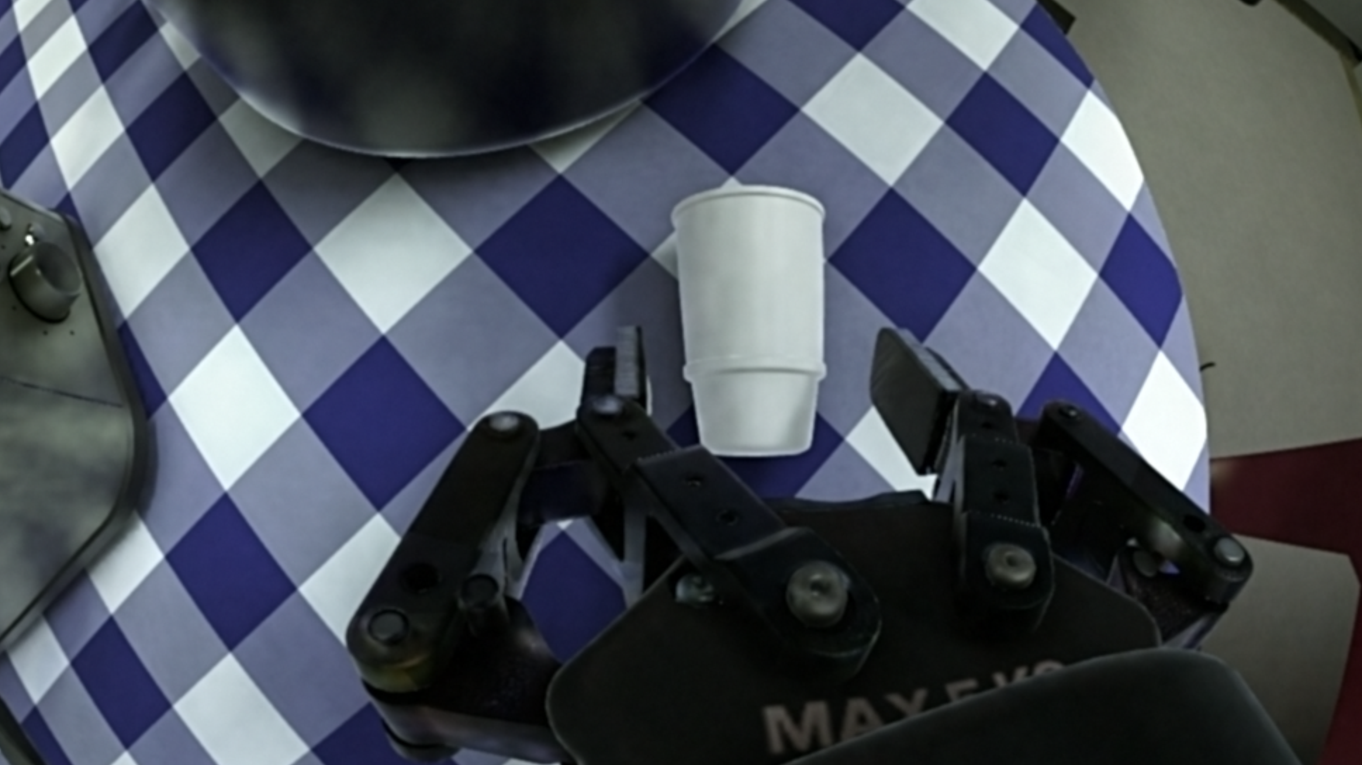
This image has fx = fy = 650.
Q1. width check, the white container vs 2 centimetres: is it wider
(Y/N)
A1. Y

Q2. Could you tell me how long the white container is in the real world, in centimeters? Tell me briefly.
A2. The longest visible dimension of the white container is 7.1 centimetres.

Q3. Tell me the distance from the viewpoint to the white container. I need it in centimeters. Tell me briefly.
A3. The z-distance from the camera to the white container is 16.5 centimetres.

